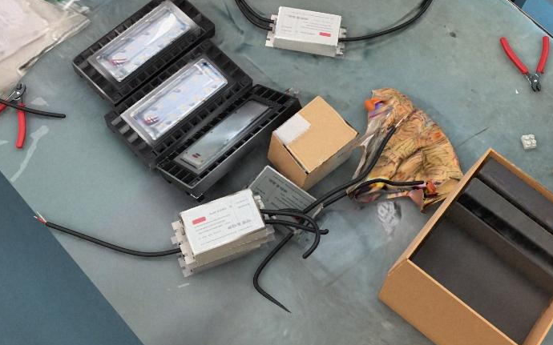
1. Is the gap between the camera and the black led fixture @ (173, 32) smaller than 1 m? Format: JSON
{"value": false}
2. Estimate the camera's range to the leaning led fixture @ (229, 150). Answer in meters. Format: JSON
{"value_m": 1.25}
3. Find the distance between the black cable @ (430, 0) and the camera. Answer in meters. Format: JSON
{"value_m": 1.48}
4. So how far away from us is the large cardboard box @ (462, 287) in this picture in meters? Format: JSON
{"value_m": 1.10}
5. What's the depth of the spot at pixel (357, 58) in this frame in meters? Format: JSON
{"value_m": 1.43}
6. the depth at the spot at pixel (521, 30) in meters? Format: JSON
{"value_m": 1.48}
